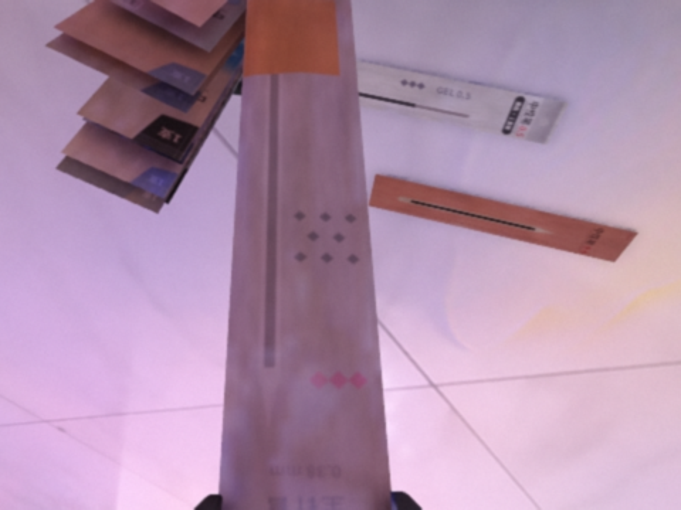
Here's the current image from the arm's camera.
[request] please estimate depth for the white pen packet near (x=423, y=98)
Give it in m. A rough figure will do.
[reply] 0.34m
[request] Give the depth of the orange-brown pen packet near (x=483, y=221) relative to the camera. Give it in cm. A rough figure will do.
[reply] 41cm
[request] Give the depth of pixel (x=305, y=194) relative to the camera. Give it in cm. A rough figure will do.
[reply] 13cm
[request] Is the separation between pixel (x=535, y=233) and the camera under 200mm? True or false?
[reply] false
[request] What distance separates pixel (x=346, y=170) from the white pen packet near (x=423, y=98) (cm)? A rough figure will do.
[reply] 23cm
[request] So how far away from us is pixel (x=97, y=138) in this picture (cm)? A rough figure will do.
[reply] 17cm
